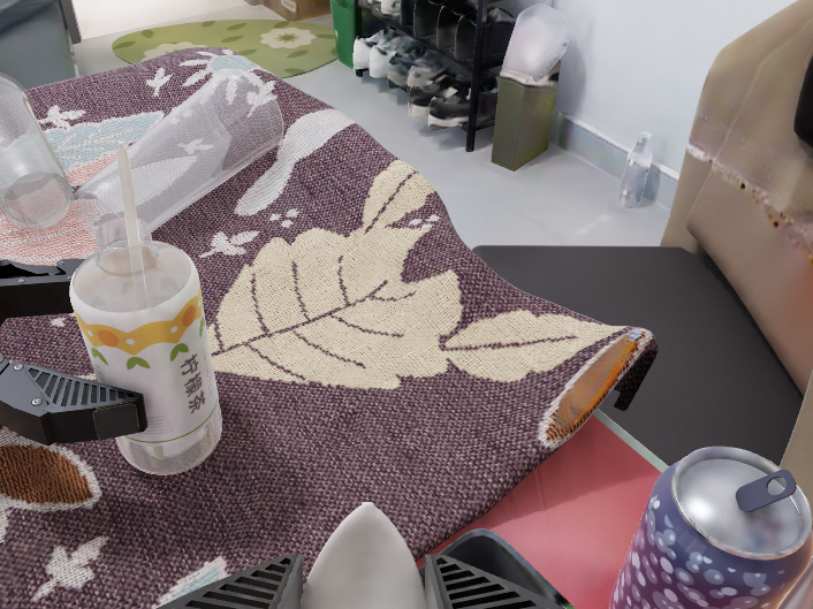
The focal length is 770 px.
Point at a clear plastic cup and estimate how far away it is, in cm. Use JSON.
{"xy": [175, 145], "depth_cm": 62.6}
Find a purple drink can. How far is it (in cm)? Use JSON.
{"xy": [752, 535], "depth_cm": 30.4}
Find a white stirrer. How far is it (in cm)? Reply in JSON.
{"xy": [130, 206], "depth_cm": 37.0}
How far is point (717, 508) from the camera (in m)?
0.313
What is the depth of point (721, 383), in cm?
90.4
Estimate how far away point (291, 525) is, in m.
0.424
